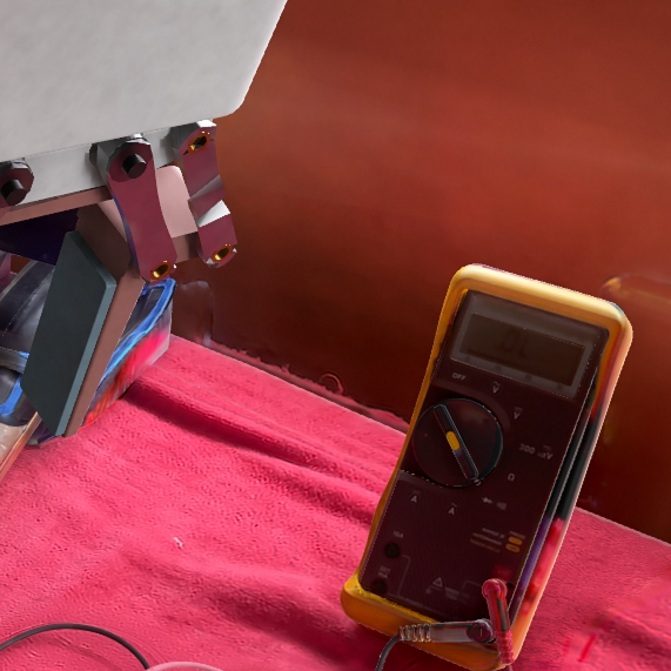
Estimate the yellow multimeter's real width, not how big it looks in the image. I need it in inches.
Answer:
3.3 in
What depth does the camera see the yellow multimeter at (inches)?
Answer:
24.4 in
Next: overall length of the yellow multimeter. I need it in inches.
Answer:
7.2 in
